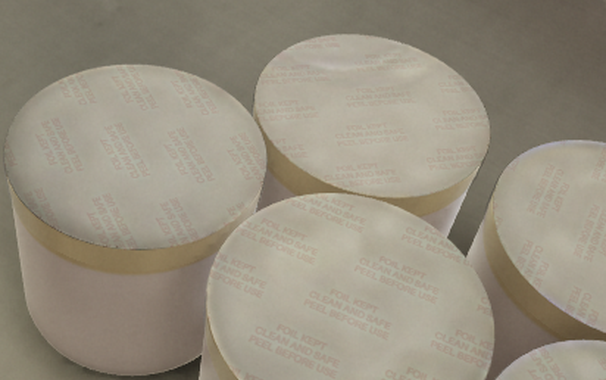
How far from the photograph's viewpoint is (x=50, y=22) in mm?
353

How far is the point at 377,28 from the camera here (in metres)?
0.380

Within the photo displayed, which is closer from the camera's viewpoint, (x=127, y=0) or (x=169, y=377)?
(x=169, y=377)

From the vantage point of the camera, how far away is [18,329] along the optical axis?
258 millimetres

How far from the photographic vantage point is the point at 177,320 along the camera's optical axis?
0.774 ft

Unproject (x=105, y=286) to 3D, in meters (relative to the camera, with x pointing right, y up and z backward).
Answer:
(-0.048, -0.023, -0.220)

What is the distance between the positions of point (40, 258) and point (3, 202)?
73 mm

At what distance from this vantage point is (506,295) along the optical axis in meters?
0.231

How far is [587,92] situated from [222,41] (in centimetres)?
14.7

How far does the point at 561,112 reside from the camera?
0.360 m

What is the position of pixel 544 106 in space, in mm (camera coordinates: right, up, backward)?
(94, 32, -361)

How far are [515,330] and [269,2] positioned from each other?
200 mm

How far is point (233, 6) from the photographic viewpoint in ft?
1.237

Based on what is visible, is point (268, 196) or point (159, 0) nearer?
point (268, 196)

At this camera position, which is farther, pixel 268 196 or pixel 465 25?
pixel 465 25

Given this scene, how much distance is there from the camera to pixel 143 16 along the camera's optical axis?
0.364m

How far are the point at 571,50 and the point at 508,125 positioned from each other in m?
0.061

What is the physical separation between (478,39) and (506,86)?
29 millimetres

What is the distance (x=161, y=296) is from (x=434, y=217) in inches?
2.99

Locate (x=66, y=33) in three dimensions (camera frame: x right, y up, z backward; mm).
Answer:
(-91, 61, -351)

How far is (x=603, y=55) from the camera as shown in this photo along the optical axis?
389 mm
